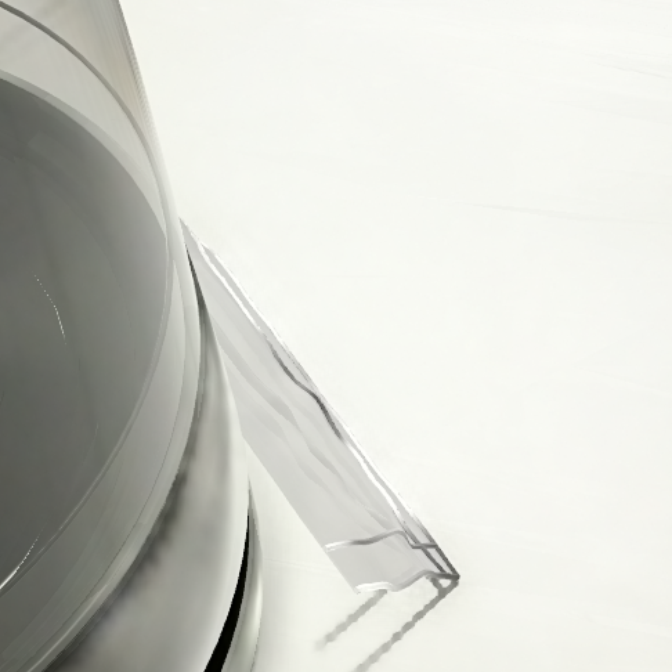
distance camera to the spot at pixel <299, 604>	36.2 cm.
distance camera to the spot at pixel <329, 241>	41.1 cm.
distance camera to the spot at pixel <483, 387>	38.6 cm.
